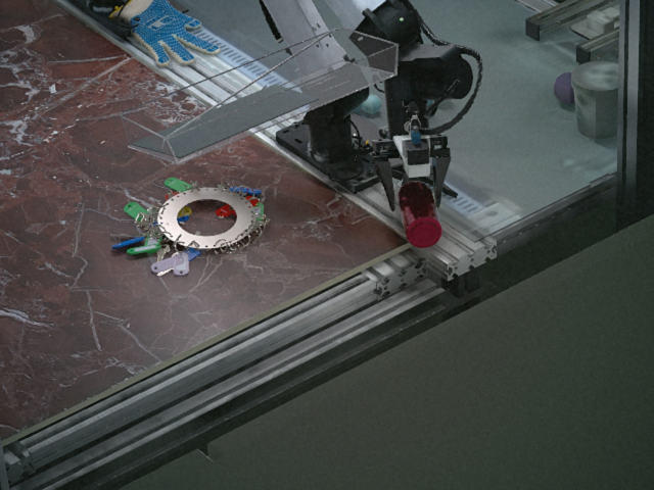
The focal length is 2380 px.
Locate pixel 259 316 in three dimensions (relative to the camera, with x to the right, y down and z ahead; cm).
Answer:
(-9.2, 9.8, 323.5)

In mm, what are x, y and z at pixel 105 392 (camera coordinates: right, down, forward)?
(-289, 193, 3114)

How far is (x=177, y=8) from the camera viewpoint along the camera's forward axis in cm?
393.5

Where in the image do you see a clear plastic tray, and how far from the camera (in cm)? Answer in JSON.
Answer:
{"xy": [334, 68], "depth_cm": 313.2}

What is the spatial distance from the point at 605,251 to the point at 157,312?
178.3cm

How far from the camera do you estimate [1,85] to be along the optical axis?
3773 millimetres

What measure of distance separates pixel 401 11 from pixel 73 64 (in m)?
0.70

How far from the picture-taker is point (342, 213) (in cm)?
342.7

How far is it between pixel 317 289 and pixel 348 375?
1.86 metres

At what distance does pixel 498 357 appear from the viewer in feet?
4.67

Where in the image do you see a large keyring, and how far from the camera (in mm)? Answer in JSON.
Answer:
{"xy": [158, 221], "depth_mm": 3404}

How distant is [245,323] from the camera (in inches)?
126.92

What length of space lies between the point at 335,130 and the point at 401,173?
12.1 cm

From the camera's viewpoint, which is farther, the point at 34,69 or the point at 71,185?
the point at 34,69

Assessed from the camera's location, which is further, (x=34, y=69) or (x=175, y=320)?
(x=34, y=69)

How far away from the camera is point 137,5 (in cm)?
391.2

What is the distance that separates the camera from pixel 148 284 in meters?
3.31

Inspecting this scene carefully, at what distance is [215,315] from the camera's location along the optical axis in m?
3.24

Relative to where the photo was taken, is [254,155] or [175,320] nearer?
[175,320]
